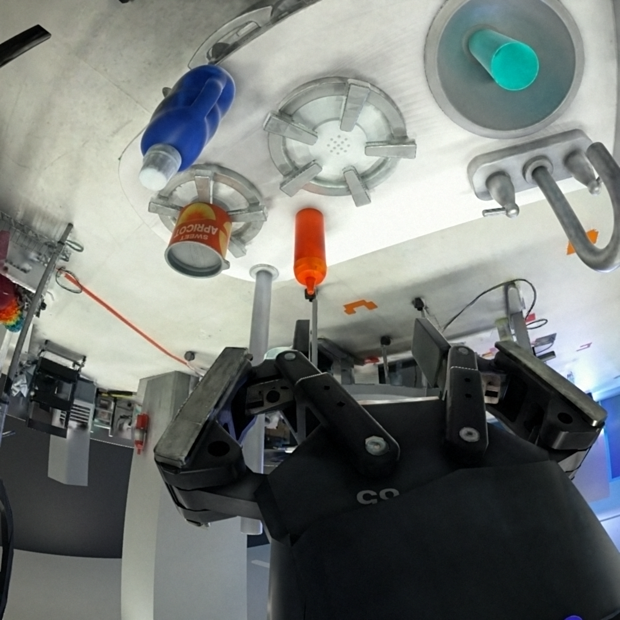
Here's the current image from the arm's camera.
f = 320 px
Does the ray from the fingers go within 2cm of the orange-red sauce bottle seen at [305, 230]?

No

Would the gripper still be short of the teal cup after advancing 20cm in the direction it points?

No

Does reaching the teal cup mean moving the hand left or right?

Right

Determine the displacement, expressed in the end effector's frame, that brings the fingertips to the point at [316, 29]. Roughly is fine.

Left: 2cm, up: 21cm, forward: 9cm

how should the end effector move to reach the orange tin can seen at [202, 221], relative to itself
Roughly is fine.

Left: 14cm, up: 5cm, forward: 16cm

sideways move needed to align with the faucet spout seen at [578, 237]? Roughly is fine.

Right: 21cm

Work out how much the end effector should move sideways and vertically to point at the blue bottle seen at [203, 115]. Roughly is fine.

Left: 10cm, up: 13cm

